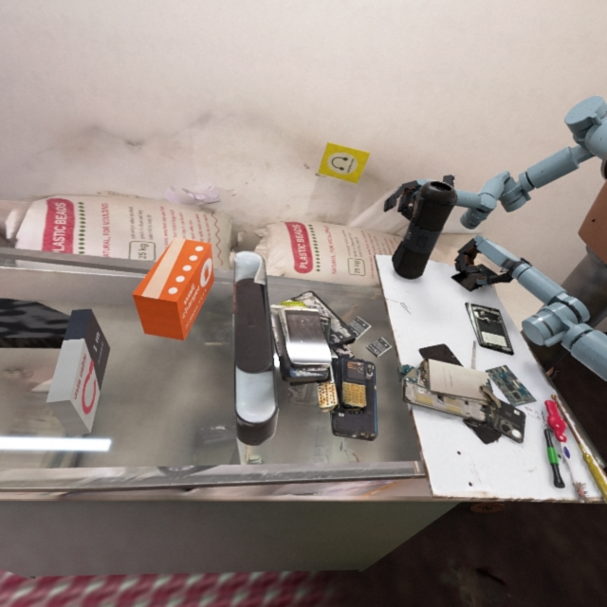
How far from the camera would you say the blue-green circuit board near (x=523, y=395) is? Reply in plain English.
The blue-green circuit board near (x=523, y=395) sits about 695 mm away.
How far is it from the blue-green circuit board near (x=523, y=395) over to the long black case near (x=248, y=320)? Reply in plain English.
Around 582 mm.
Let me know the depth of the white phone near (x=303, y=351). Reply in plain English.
Depth: 650 mm.
